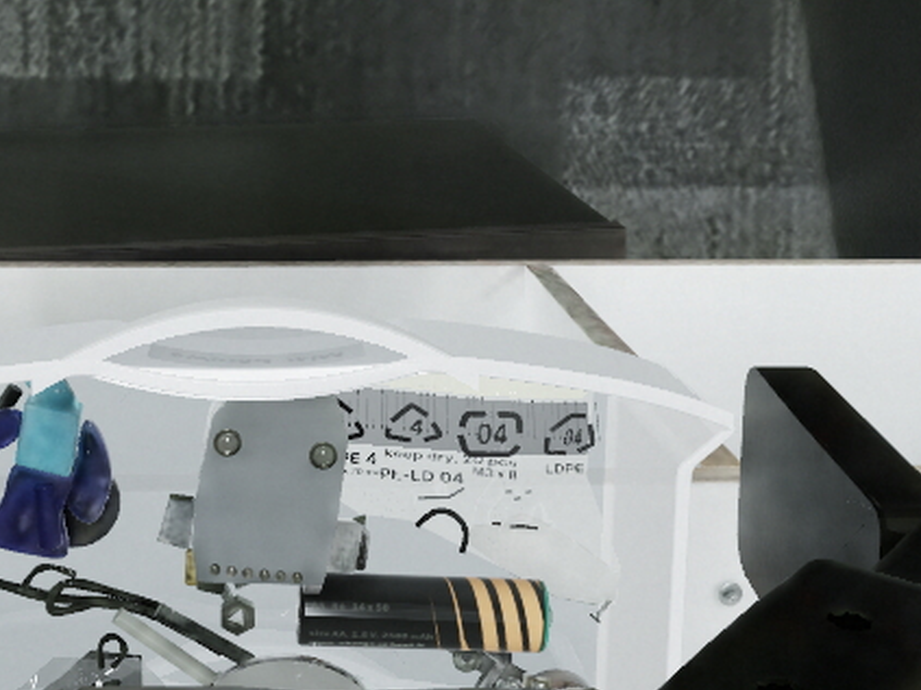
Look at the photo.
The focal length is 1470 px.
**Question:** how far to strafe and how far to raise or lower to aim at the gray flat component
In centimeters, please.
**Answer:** Move 1.3 centimeters to the left and 4.8 centimeters down to align with the gray flat component.

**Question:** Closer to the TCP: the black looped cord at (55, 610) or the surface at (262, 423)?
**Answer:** The surface at (262, 423).

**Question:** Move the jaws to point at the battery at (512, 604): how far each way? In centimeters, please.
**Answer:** Adjust 3.4 centimeters to the right and 8.1 centimeters down.

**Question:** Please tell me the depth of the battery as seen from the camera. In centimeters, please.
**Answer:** Maybe 28.8 centimeters.

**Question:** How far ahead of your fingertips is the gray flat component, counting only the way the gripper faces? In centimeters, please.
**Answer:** Something like 10.5 centimeters.

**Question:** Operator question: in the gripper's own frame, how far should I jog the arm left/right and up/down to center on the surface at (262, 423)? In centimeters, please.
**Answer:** In the gripper's frame, pointing the fingers straight at the surface at (262, 423) calls for a shift of 1.4 centimeters to the left and 4.2 centimeters down.

